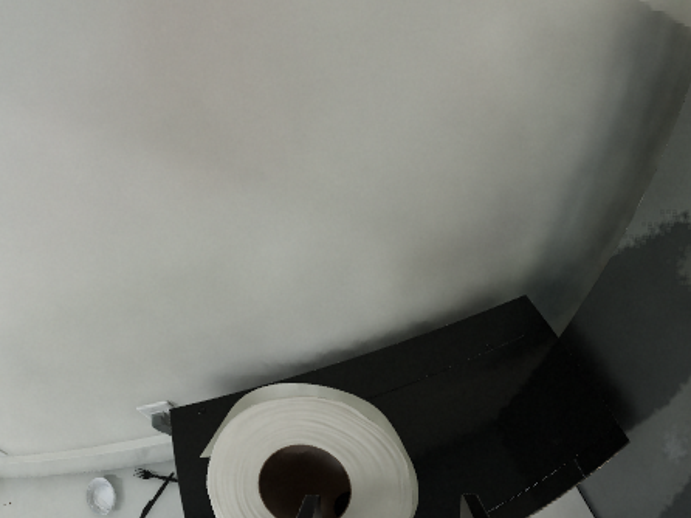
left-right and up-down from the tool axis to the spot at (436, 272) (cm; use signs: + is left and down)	(-7.3, -13.5)
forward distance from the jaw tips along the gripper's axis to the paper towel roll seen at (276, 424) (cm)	2.6
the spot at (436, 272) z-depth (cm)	52.1
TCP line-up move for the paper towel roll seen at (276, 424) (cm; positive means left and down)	(5.6, -3.0)
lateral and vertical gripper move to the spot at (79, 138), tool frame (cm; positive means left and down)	(25.9, -21.8)
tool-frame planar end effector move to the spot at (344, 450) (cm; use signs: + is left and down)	(2.2, -2.1)
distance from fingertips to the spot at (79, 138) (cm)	34.4
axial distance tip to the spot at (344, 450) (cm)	1.9
